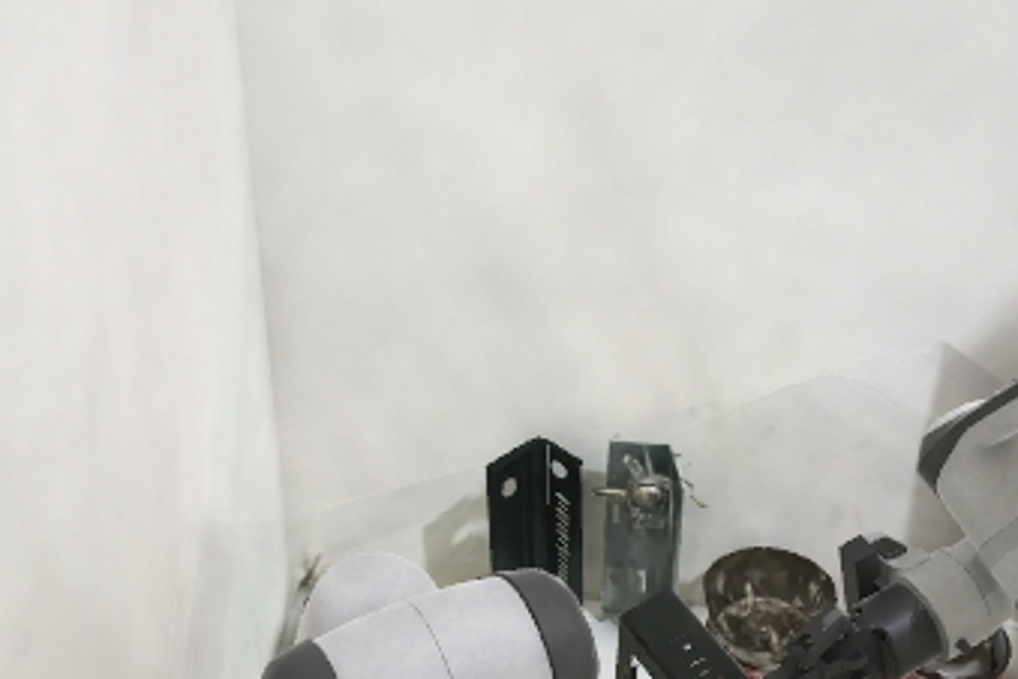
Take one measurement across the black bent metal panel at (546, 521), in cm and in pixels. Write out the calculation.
True size ≈ 10.3 cm
Opposite edges: (489, 521), (582, 521)
Apparent size = 582 - 489 = 93 px
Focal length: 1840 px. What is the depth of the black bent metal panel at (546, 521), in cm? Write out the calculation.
Distance = focal length * true size / apparent size = 1840 * 10.3 / 93 = 203.8 cm
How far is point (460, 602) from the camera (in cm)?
113.6
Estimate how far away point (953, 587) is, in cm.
161.3
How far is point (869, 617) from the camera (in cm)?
161.1
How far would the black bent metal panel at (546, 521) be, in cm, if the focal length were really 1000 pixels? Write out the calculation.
Distance = focal length * true size / apparent size = 1000 * 10.3 / 93 = 110.8 cm
